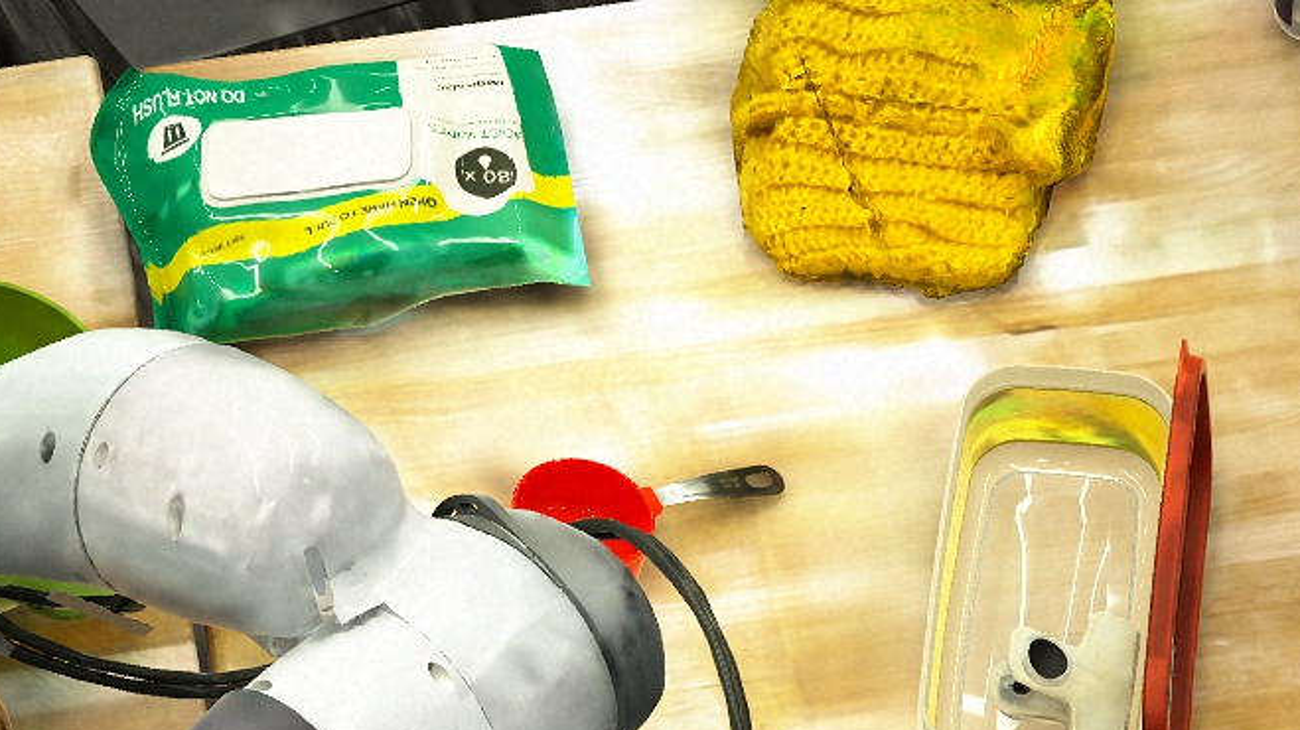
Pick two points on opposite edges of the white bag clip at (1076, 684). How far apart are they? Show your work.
Physical size ≈ 7.1 cm
Edges: (990, 673), (1133, 692)
Size in pixels = √((1133 − 990)² + (692 − 673)²) = 144 px
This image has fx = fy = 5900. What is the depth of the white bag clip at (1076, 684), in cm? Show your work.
Depth = focal length × physical size ÷ size in pixels = 5900 × 7.1 ÷ 144 = 290.9 cm
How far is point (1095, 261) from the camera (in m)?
3.079
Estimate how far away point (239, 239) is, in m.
3.045
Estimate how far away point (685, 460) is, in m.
3.012
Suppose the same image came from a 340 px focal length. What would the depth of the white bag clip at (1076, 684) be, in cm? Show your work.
Depth = focal length × physical size ÷ size in pixels = 340 × 7.1 ÷ 144 = 16.8 cm
